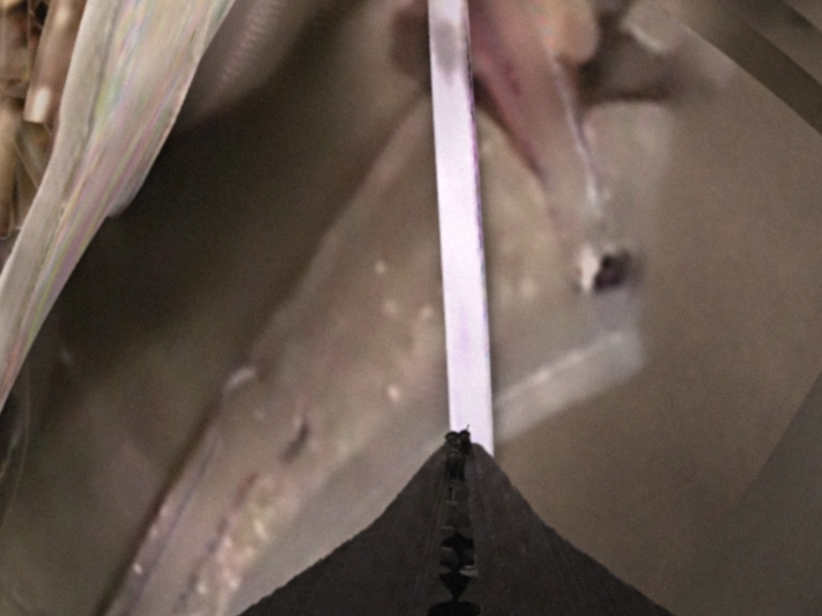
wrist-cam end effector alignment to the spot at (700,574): right 0.084 m, down 0.103 m
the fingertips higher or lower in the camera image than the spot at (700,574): higher
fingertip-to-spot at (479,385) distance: 0.093 m
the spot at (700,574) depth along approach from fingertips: 0.065 m
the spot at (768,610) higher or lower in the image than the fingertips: lower
